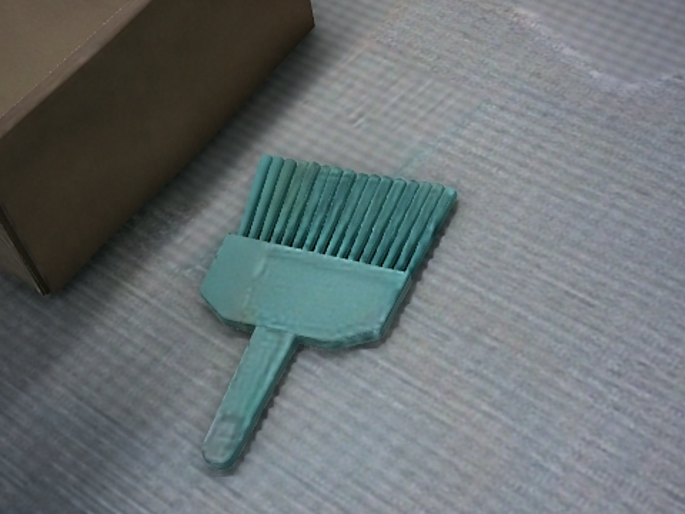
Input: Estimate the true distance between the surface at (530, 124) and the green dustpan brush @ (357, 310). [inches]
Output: 6.4
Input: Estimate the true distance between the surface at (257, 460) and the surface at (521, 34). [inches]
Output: 12.5
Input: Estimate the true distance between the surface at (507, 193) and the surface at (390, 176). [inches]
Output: 2.7
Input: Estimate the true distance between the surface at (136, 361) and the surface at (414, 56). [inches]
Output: 10.3
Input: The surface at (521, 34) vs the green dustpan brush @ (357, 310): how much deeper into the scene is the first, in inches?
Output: 4.5
